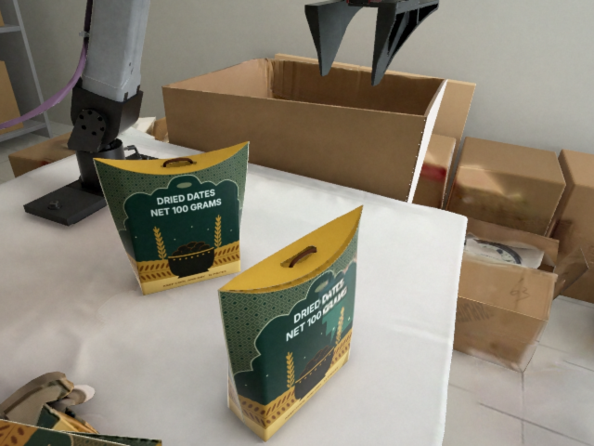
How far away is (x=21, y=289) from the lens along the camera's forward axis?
1.454 ft

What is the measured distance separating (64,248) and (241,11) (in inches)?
74.12

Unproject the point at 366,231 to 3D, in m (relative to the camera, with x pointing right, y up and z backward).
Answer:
(0.096, -0.012, -0.573)

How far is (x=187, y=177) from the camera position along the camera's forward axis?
1.314 feet

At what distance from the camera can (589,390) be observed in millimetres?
1258

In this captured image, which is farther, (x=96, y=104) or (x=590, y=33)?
(x=590, y=33)

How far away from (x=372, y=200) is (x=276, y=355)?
416 mm

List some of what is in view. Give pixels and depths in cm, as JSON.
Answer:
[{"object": "brown carton", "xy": [499, 289], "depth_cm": 126.2}]

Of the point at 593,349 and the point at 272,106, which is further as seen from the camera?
the point at 593,349

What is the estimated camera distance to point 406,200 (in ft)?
2.224

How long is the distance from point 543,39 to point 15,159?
1.972 m

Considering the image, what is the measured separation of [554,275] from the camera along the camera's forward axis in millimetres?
1264

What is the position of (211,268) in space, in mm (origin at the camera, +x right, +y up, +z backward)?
(-94, -50, -463)

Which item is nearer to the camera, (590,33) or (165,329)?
(165,329)

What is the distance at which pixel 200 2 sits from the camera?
211.7 centimetres

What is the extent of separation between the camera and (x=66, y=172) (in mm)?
674

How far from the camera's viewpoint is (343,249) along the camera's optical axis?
0.986 ft

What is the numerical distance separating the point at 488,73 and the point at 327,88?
1011mm
